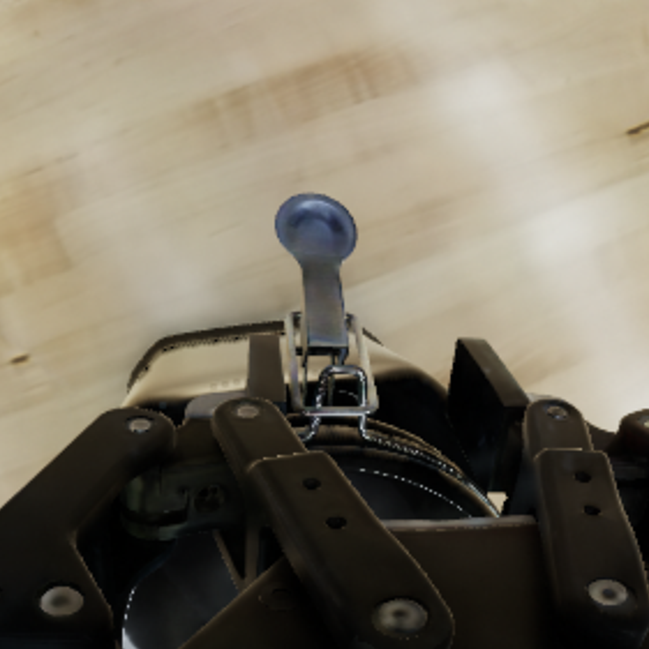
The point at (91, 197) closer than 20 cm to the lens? No.
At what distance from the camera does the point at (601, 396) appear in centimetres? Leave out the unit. 35.3
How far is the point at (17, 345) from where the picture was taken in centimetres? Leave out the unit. 30.8
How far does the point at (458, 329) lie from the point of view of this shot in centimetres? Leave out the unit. 33.8
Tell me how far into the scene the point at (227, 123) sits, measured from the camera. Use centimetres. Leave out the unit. 31.3
